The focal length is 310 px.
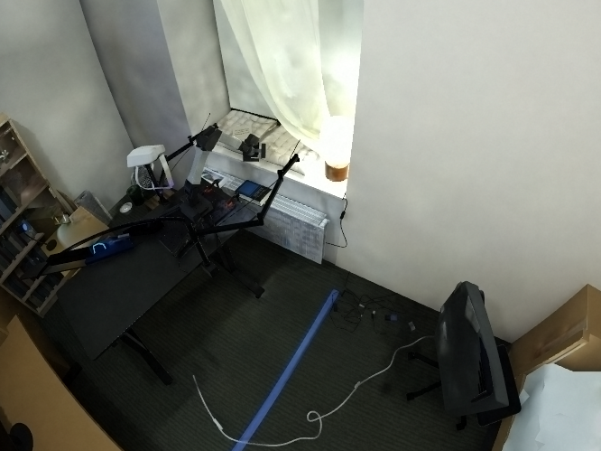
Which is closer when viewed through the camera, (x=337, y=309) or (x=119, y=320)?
(x=119, y=320)

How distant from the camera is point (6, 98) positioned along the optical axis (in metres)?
1.44

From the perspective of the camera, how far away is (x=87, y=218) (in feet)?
5.84

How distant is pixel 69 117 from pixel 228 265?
6.155ft

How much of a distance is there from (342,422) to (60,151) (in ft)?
9.84

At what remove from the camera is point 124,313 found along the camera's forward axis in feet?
4.46

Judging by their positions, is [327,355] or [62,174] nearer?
[327,355]

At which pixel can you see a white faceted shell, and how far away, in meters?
[134, 156], 1.519 meters

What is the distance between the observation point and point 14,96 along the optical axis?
4.907 feet

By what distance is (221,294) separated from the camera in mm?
2254

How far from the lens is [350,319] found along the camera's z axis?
2119 mm

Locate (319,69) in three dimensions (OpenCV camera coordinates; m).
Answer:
(0.115, -0.872, 1.604)

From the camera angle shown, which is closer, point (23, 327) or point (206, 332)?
point (23, 327)

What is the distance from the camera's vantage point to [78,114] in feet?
6.91

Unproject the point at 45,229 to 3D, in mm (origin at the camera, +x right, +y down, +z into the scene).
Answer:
(-1954, 19, 1848)

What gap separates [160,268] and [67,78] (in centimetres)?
186.7

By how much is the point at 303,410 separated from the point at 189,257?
117.5cm

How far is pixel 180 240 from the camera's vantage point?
1627mm
